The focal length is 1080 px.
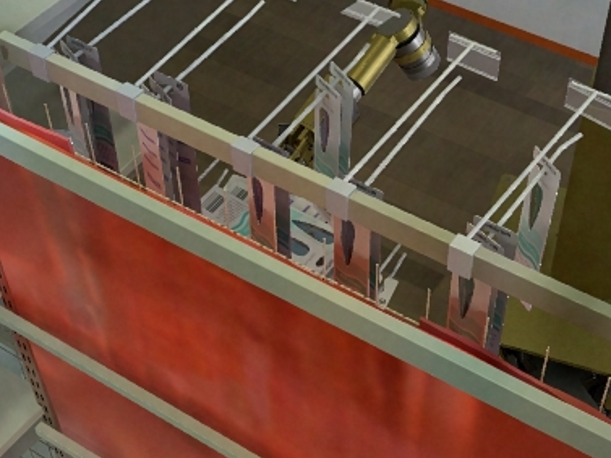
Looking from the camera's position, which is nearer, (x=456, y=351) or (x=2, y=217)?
(x=456, y=351)

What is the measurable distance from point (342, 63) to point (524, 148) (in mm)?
648

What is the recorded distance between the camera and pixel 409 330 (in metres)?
0.975

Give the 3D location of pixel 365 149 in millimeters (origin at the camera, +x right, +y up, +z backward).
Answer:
(171, 226, -3056)

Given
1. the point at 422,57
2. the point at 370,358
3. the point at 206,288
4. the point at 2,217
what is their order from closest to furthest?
the point at 370,358 → the point at 206,288 → the point at 2,217 → the point at 422,57

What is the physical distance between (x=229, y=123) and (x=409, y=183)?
22.48 inches

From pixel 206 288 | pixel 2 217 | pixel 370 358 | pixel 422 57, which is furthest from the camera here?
pixel 422 57

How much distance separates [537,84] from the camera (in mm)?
3234

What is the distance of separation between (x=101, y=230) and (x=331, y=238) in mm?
398

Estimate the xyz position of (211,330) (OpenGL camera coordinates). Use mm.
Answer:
(-106, -116, -1243)

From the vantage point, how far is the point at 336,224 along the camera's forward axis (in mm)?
1192

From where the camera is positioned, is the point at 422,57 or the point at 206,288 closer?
the point at 206,288

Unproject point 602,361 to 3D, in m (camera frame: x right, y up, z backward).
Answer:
(0.611, -0.274, -2.198)

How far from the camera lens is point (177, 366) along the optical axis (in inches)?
53.36

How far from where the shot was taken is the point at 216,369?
129.8 centimetres

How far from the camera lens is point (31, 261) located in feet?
4.645

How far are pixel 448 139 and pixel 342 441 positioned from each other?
6.406 feet

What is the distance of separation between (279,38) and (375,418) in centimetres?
241.8

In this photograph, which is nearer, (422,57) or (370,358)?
(370,358)

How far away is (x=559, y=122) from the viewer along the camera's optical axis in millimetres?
3116

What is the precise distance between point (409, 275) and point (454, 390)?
5.594ft

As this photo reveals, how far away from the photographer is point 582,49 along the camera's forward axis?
10.279 feet

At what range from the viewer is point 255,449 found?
4.497 ft
